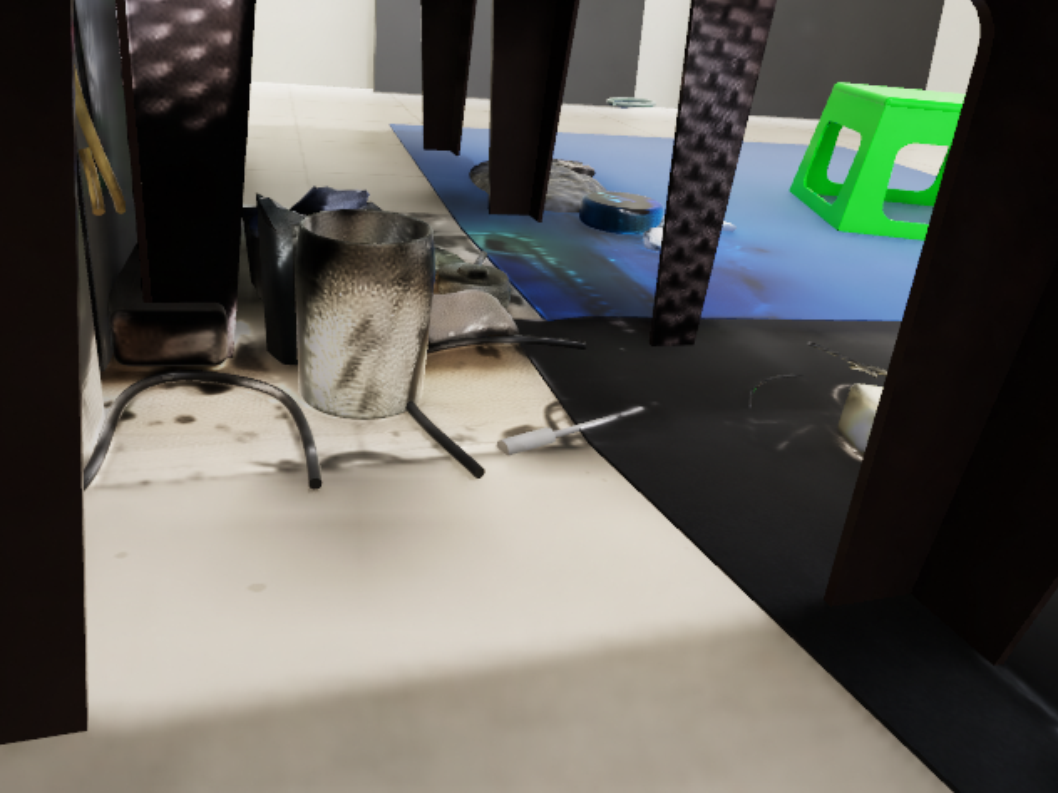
The mottled cylindrical container, length end to end in inches? Leave out the unit.
6.2
Planning a pinch grasp on the mottled cylindrical container: how wide is it in inches? Leave out the unit.
3.7
